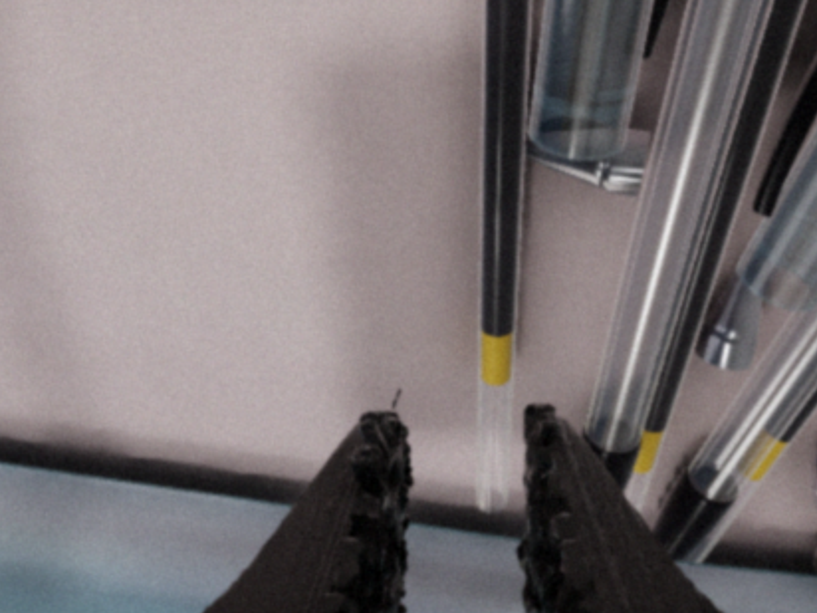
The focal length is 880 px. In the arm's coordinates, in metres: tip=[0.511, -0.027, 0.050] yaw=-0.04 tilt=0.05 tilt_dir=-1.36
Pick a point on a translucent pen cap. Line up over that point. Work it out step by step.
Translucent pen cap: at (574, 125)
Going straight down, the gripper lands at: (461, 261)
Error right in the picture: about 0.012 m
Error up in the picture: about 0.028 m
Picture right, in the arm's axes = (cos(yaw), sin(yaw)) = (cos(-0.04), sin(-0.04)) = (0.999, -0.040)
Picture up, in the arm's axes = (-sin(yaw), cos(yaw)) = (0.040, 0.999)
Move = error right * picture right + error up * picture up = 0.012 * (0.999, -0.040) + 0.028 * (0.040, 0.999) = (0.013, 0.027) m
New position = tip + move = (0.511, -0.027) + (0.013, 0.027) = (0.524, 0.000) m
Distance to move = sqrt(0.013^2 + 0.027^2) = 0.030 m
Lined up already (within 0.02 m)? 0.030 >= 0.02, so no
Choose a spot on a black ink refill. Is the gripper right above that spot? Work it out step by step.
Black ink refill: at (494, 475)
Going straight down, the gripper lands at: (461, 261)
Error right in the picture: about 0.006 m
Error up in the picture: about -0.040 m
Picture right, in the arm's axes = (cos(yaw), sin(yaw)) = (cos(-0.04), sin(-0.04)) = (0.999, -0.040)
Picture up, in the arm's axes = (-sin(yaw), cos(yaw)) = (0.040, 0.999)
Move = error right * picture right + error up * picture up = 0.006 * (0.999, -0.040) + (-0.040) * (0.040, 0.999) = (0.004, -0.040) m
New position = tip + move = (0.511, -0.027) + (0.004, -0.040) = (0.515, -0.067) m
Distance to move = sqrt(0.004^2 + (-0.040)^2) = 0.040 m
Lined up (within 0.02 m)? 0.040 >= 0.02, so no
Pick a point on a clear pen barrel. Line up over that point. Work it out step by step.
Clear pen barrel: at (712, 96)
Going straight down, the gripper lands at: (461, 261)
Error right in the picture: about 0.028 m
Error up in the picture: about 0.031 m
Picture right, in the arm's axes = (cos(yaw), sin(yaw)) = (cos(-0.04), sin(-0.04)) = (0.999, -0.040)
Picture up, in the arm's axes = (-sin(yaw), cos(yaw)) = (0.040, 0.999)
Move = error right * picture right + error up * picture up = 0.028 * (0.999, -0.040) + 0.031 * (0.040, 0.999) = (0.029, 0.030) m
New position = tip + move = (0.511, -0.027) + (0.029, 0.030) = (0.540, 0.003) m
Distance to move = sqrt(0.029^2 + 0.030^2) = 0.042 m
Lined up already (within 0.02 m)? 0.042 >= 0.02, so no
